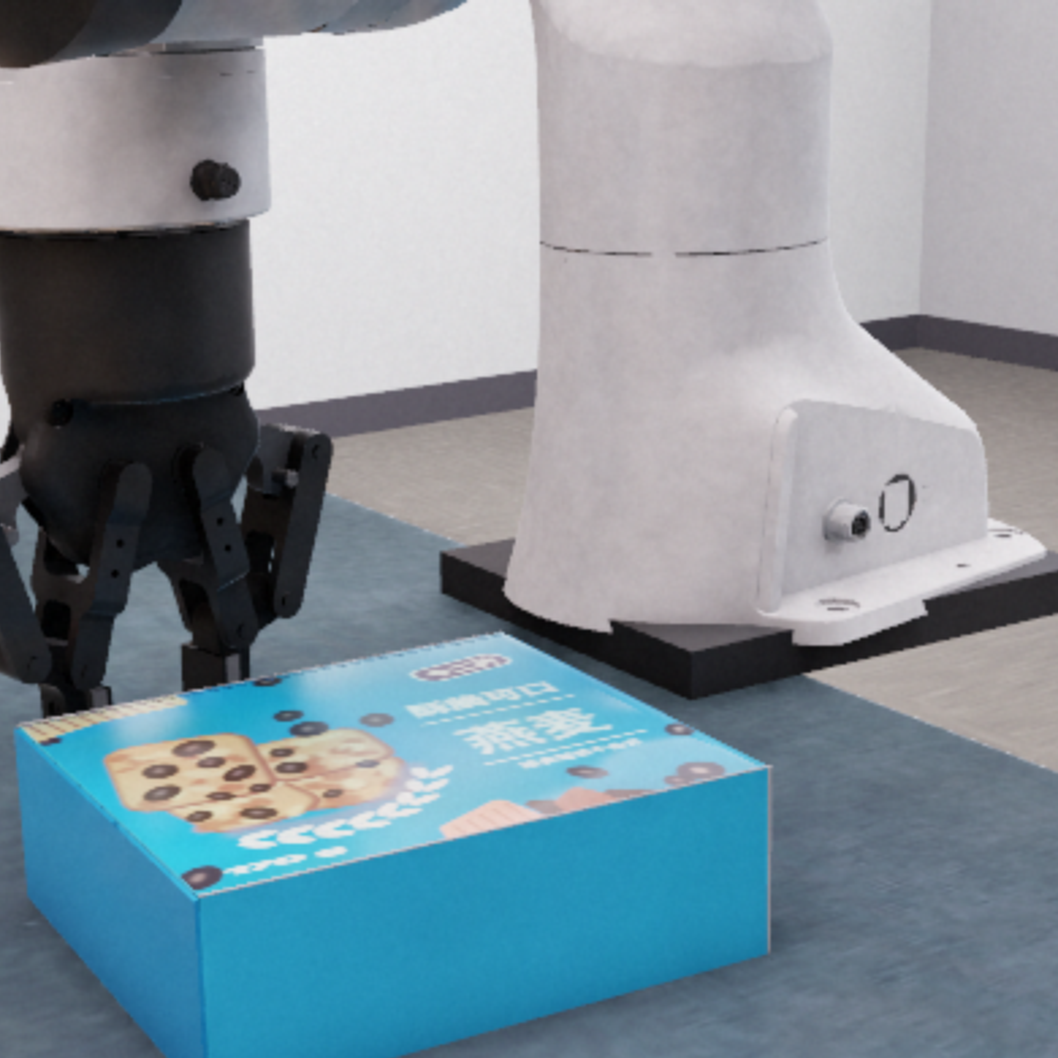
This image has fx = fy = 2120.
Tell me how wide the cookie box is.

0.194 meters

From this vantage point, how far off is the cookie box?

0.507 meters

